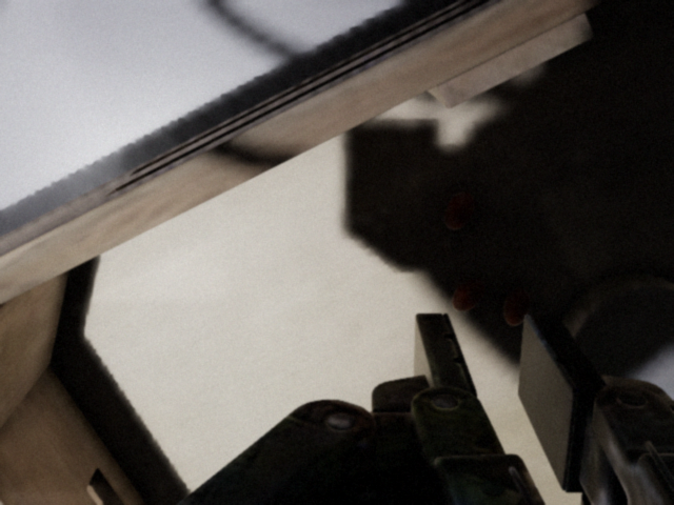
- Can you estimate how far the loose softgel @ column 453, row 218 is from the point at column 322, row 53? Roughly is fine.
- A string stretched from the point at column 322, row 53 to the loose softgel @ column 453, row 218 would measure 5 centimetres.
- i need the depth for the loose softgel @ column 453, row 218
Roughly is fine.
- The estimated depth of the loose softgel @ column 453, row 218 from the camera is 19 centimetres.
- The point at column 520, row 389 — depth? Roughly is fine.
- The distance from the camera to the point at column 520, row 389 comes out to 17 centimetres.
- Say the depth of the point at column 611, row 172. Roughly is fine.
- From the viewpoint of this photo, the point at column 611, row 172 is 20 centimetres away.
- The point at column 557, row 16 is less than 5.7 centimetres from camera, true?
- nope
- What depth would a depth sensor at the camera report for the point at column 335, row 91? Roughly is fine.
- Looking through the camera, the point at column 335, row 91 is about 14 centimetres away.
